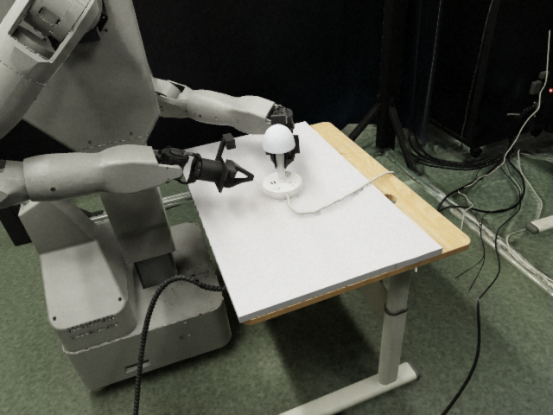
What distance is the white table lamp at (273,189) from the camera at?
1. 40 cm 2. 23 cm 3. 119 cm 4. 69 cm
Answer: 3
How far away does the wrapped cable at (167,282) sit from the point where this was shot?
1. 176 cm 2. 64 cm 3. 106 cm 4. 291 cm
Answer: 3
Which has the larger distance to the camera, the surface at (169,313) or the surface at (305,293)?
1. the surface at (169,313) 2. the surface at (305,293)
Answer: 1
